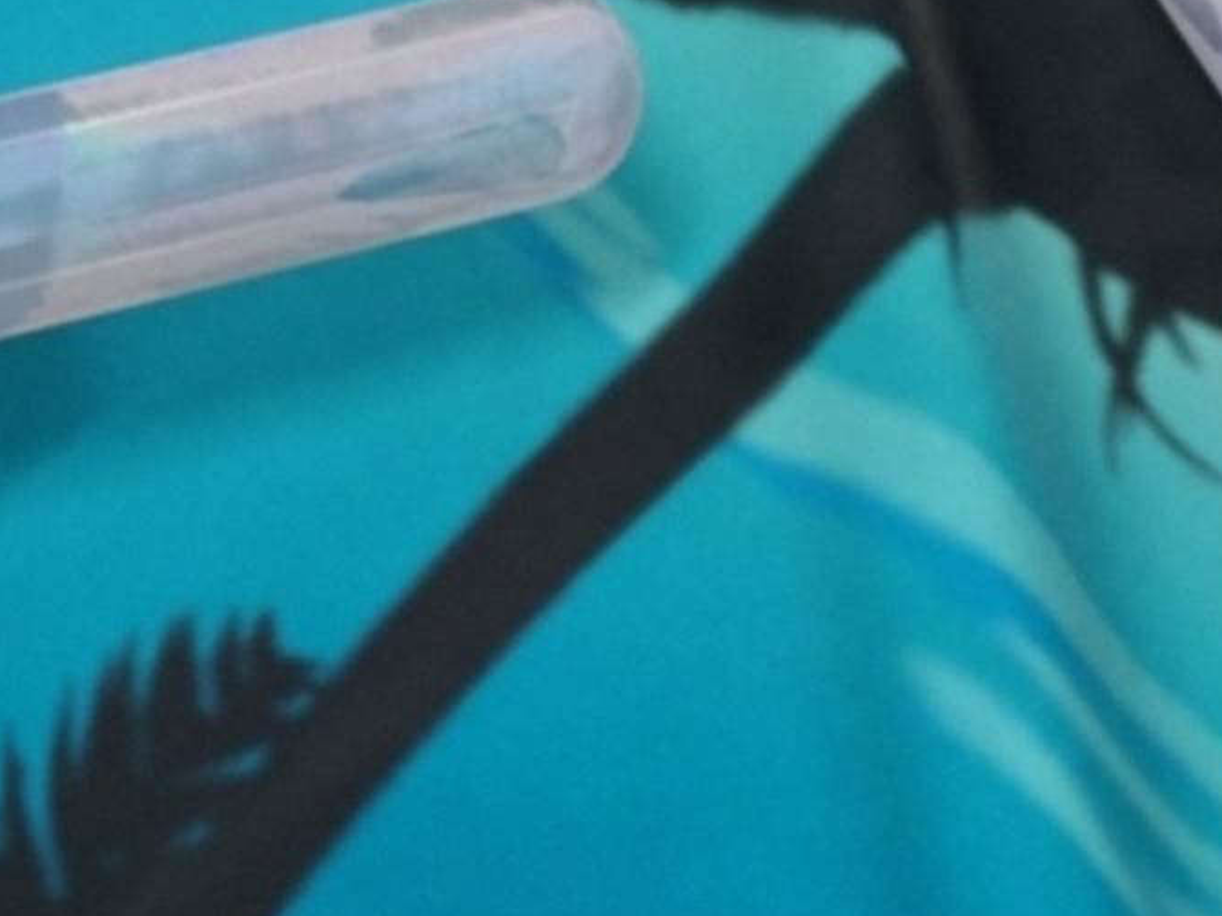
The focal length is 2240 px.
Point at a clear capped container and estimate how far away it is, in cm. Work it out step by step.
Location: (17, 173)
Endpoints: (211, 49), (266, 272)
Size in pixels = √((266 − 211)² + (272 − 49)²) = 230 px
Actual size ≈ 2.7 cm
Depth = focal length × actual size / size in pixels = 2240 × 2.7 / 230 = 26.3 cm
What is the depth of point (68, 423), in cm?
28.3
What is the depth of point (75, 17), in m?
0.303
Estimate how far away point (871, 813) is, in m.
0.266
